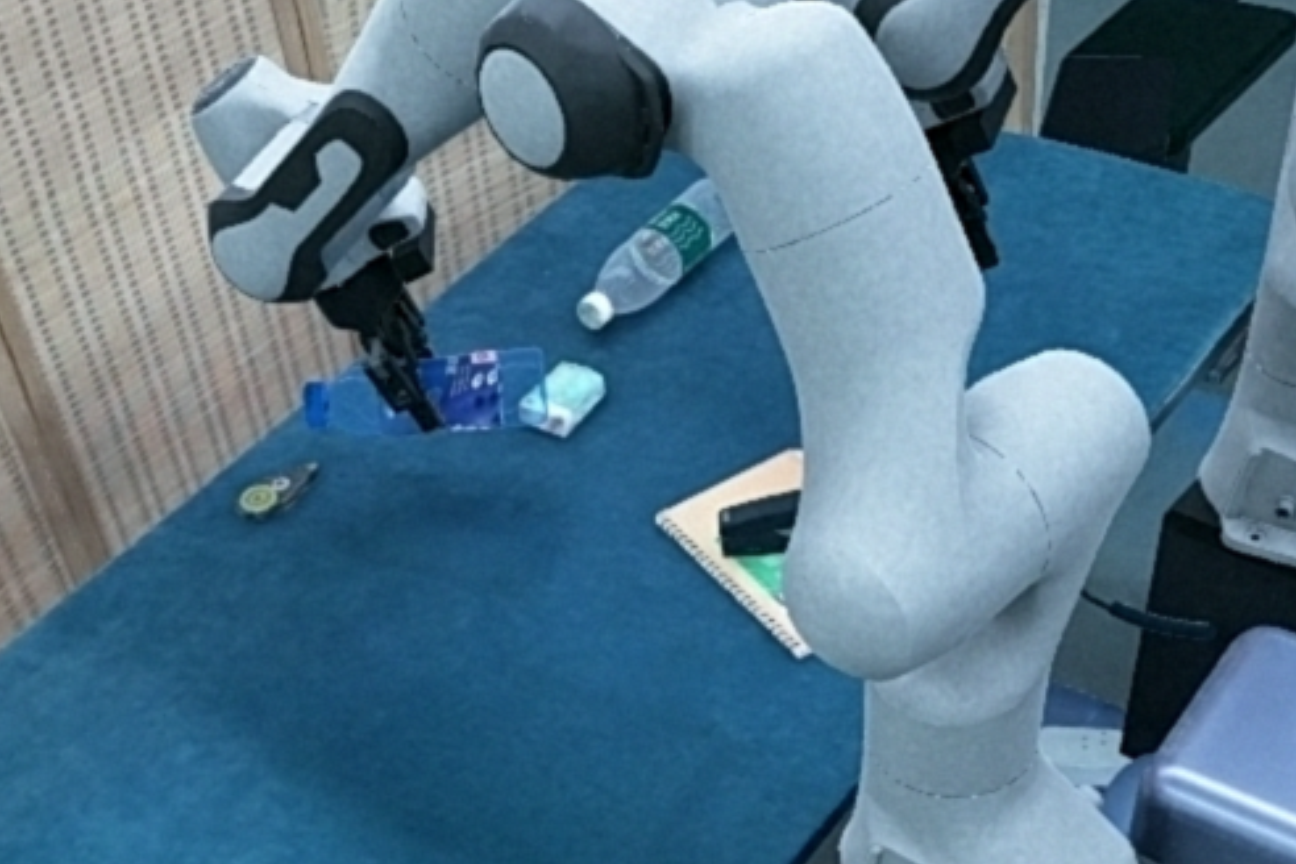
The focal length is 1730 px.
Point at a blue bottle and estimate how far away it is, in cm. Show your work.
Pixel: (509, 378)
Endpoints: (479, 353), (486, 428)
Span in pixels = √((486 - 479)² + (428 - 353)²) = 75 px
Actual span ≈ 6.5 cm
Depth = focal length × actual span / span in pixels = 1730 × 6.5 / 75 = 149.9 cm
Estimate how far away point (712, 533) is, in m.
1.519
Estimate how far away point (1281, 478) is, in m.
1.363
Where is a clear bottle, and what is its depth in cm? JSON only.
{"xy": [630, 285], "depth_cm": 173.1}
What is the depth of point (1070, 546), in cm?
98.5
